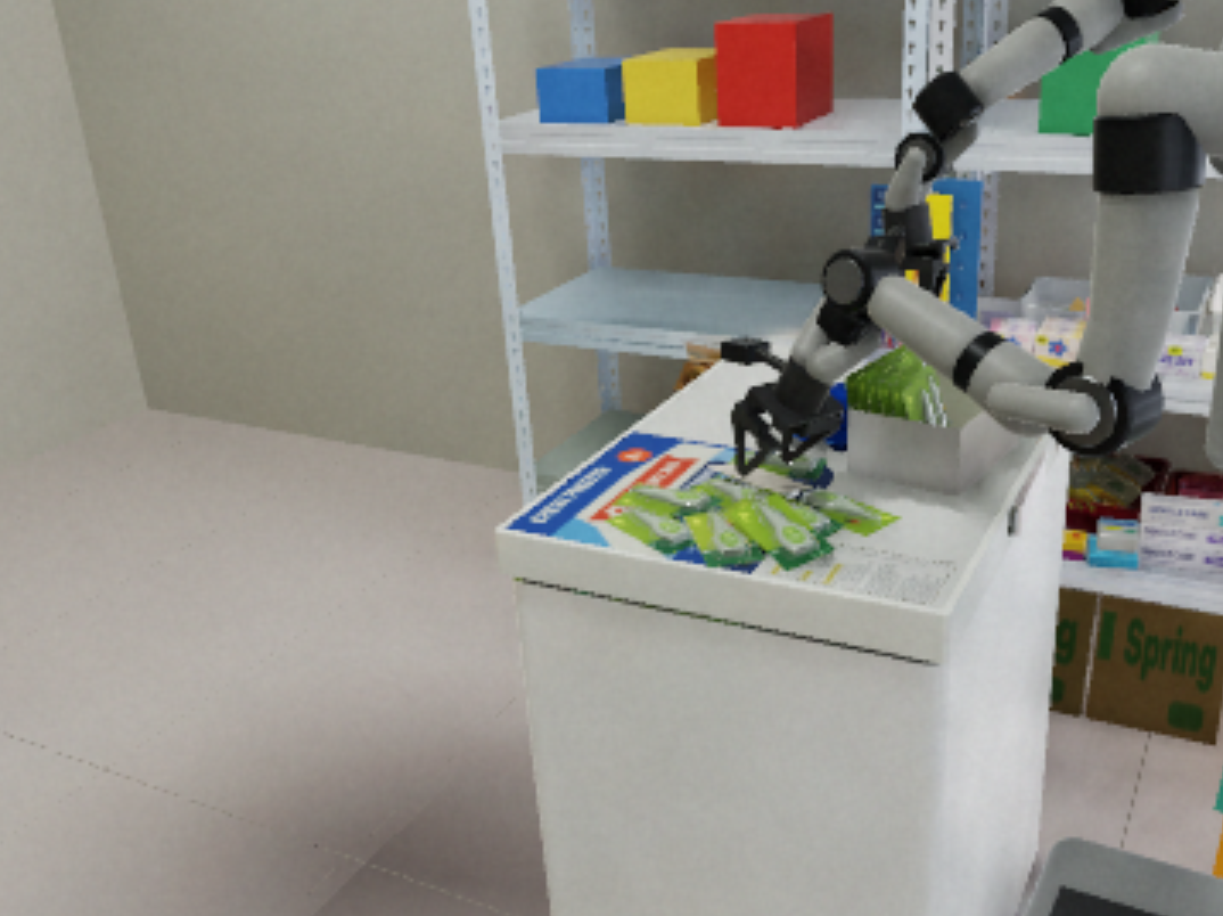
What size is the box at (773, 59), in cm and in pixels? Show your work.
Physical size: about 19.8 cm
Opposite edges: (773, 13), (773, 126)
Size in pixels = 126 - 13 = 113 px
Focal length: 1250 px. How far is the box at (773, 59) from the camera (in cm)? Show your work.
Depth = focal length * physical size / size in pixels = 1250 * 19.8 / 113 = 219.0 cm
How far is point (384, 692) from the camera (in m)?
2.592
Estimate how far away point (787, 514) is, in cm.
132.3
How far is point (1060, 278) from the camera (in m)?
2.600
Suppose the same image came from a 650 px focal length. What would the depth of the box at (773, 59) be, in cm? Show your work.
Depth = focal length * physical size / size in pixels = 650 * 19.8 / 113 = 113.9 cm
